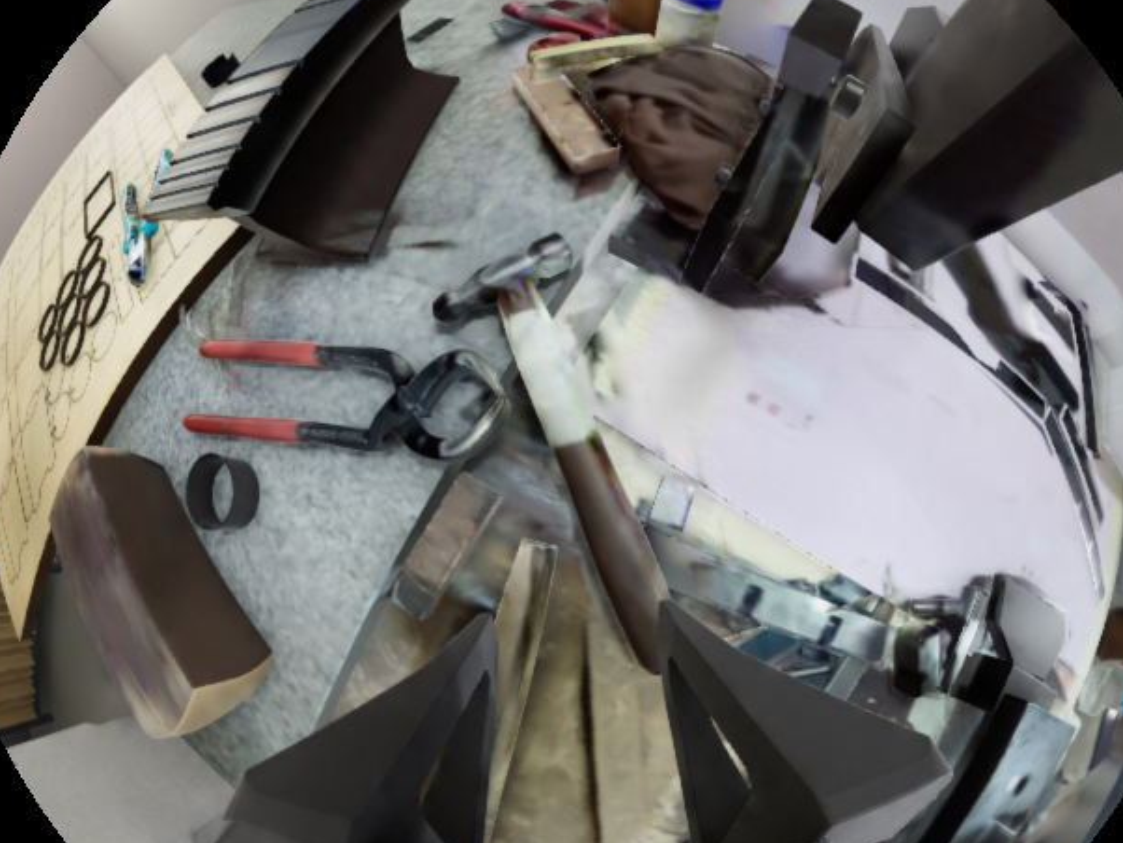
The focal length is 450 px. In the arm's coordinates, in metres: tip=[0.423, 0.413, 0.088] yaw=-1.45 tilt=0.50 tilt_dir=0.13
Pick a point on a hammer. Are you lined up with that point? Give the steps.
Hammer: pixel (597, 511)
Going straight down, the gripper lands at: (574, 568)
Error right in the image ≈ 0.011 m
Error up in the image ≈ 0.030 m
Image right, in the arm's axes = (cos(yaw), sin(yaw)) = (cos(-1.45), sin(-1.45)) = (0.121, -0.993)
Image up, in the arm's axes = (-sin(yaw), cos(yaw)) = (0.993, 0.121)
Move = error right × image right + error up × image up = 0.011 × (0.121, -0.993) + 0.030 × (0.993, 0.121) = (0.031, -0.007) m
Goal = tip + move = (0.423, 0.413) + (0.031, -0.007) = (0.454, 0.406) m
Length of the move = √(0.031² + (-0.007)²) = 0.032 m
Lined up (within 0.02 m)? 0.032 ≥ 0.02, so no
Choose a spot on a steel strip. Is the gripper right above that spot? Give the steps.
Steel strip: pixel (687, 562)
Going straight down, the gripper lands at: (574, 568)
Error right in the image ≈ 0.059 m
Error up in the image ≈ 0.001 m
Image right, in the arm's axes = (cos(yaw), sin(yaw)) = (cos(-1.45), sin(-1.45)) = (0.121, -0.993)
Image up, in the arm's axes = (-sin(yaw), cos(yaw)) = (0.993, 0.121)
Move = error right × image right + error up × image up = 0.059 × (0.121, -0.993) + 0.001 × (0.993, 0.121) = (0.008, -0.058) m
Goal = tip + move = (0.423, 0.413) + (0.008, -0.058) = (0.431, 0.355) m
Length of the move = √(0.008² + (-0.058)²) = 0.059 m
Lined up (within 0.02 m)? 0.059 ≥ 0.02, so no
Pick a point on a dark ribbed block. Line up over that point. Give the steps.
Dark ribbed block: pixel (364, 114)
Going straight down, the gripper lands at: (574, 568)
Error right in the image ≈ -0.131 m
Error up in the image ≈ 0.286 m
Image right, in the arm's axes = (cos(yaw), sin(yaw)) = (cos(-1.45), sin(-1.45)) = (0.121, -0.993)
Image up, in the arm's axes = (-sin(yaw), cos(yaw)) = (0.993, 0.121)
Move = error right × image right + error up × image up = -0.131 × (0.121, -0.993) + 0.286 × (0.993, 0.121) = (0.268, 0.165) m
Goal = tip + move = (0.423, 0.413) + (0.268, 0.165) = (0.691, 0.578) m
Length of the move = √(0.268² + 0.165²) = 0.315 m
Lined up already (within 0.02 m)? 0.315 ≥ 0.02, so no
